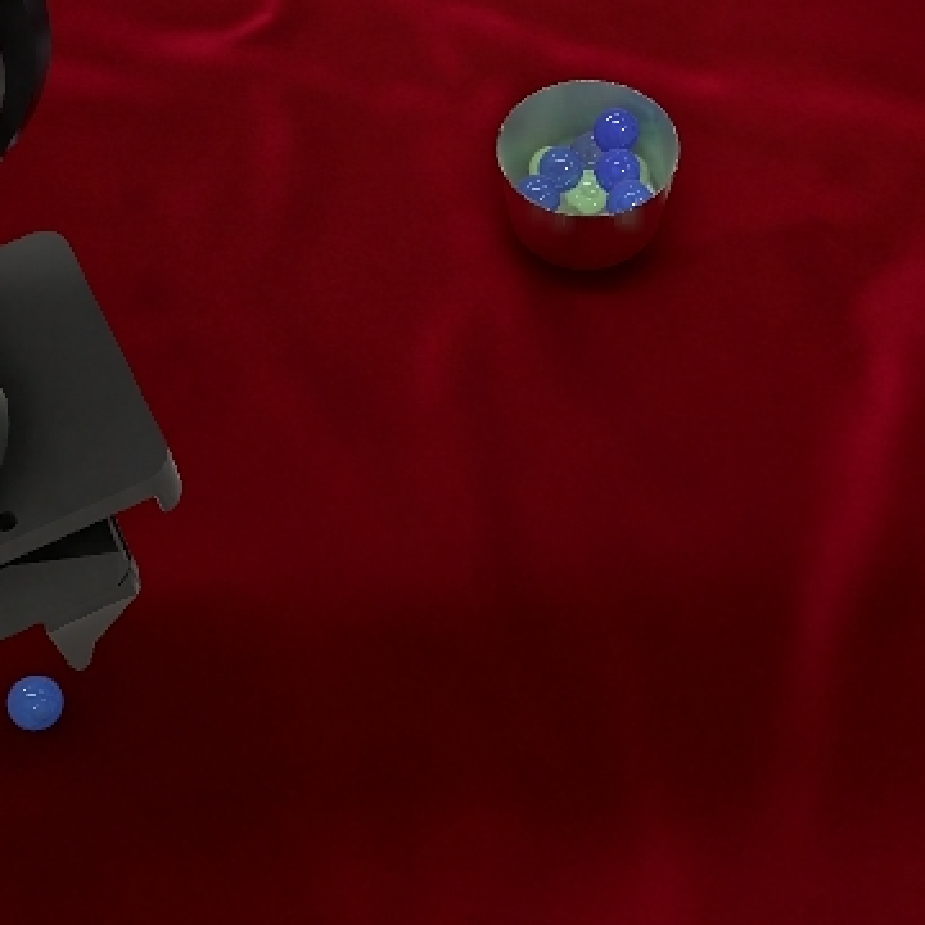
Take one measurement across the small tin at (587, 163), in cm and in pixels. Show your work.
Physical size ≈ 5.7 cm
Edge pixels: (587, 80), (587, 269)
Apparent size = 269 - 80 = 189 px
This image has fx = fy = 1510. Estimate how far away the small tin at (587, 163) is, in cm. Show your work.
Distance = focal length × physical size / apparent size = 1510 × 5.7 / 189 = 45.5 cm
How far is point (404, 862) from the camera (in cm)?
36.2
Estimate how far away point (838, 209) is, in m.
0.461
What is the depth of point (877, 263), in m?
0.448
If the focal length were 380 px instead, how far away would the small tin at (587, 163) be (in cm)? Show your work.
Distance = focal length × physical size / apparent size = 380 × 5.7 / 189 = 11.5 cm
